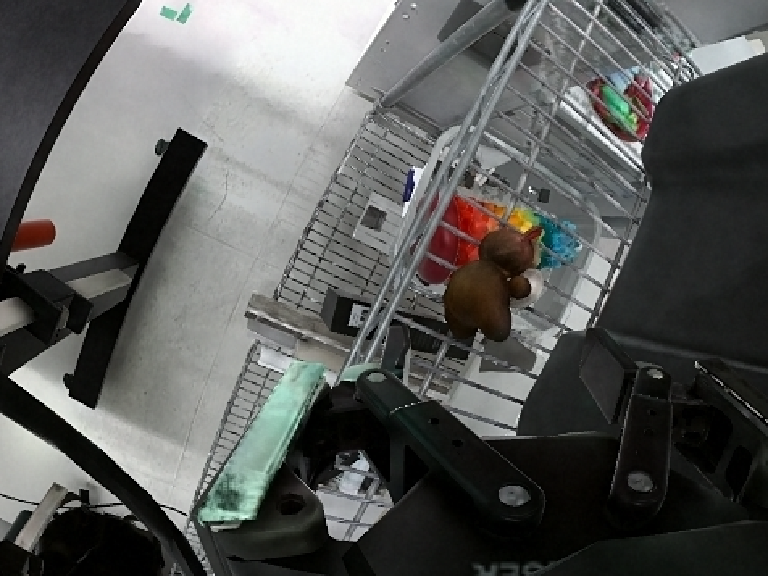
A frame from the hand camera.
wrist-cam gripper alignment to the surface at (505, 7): right: 5.6 centimeters, then up: 22.9 centimeters
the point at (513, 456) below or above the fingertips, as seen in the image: below
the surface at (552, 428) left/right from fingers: right: 4.9 centimeters
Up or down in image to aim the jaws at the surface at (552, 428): down
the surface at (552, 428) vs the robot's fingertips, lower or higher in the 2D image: lower
